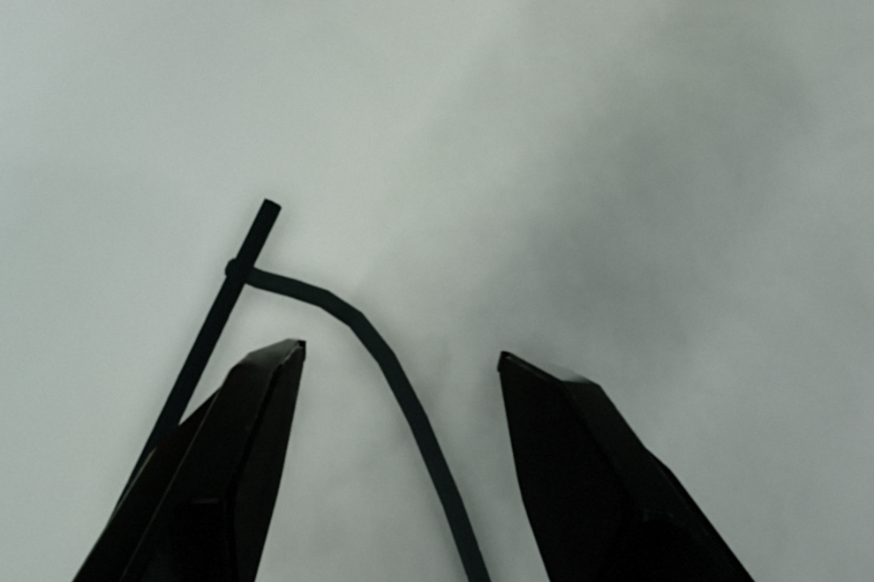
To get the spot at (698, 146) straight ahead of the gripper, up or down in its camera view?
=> It's up.
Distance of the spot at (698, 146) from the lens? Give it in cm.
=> 13.8 cm.
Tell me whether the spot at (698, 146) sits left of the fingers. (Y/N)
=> N
